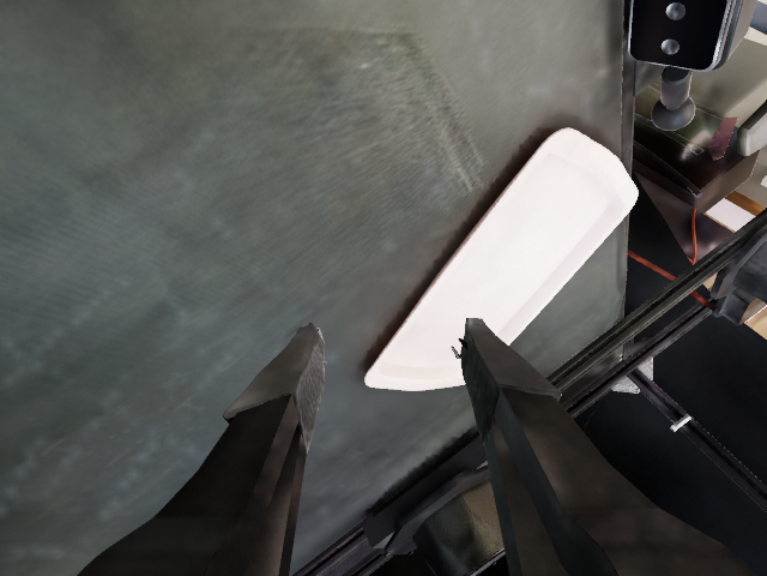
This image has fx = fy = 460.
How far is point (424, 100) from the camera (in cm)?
20.8
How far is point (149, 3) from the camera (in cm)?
13.6
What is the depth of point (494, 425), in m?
0.108
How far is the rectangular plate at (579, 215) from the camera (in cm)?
32.9
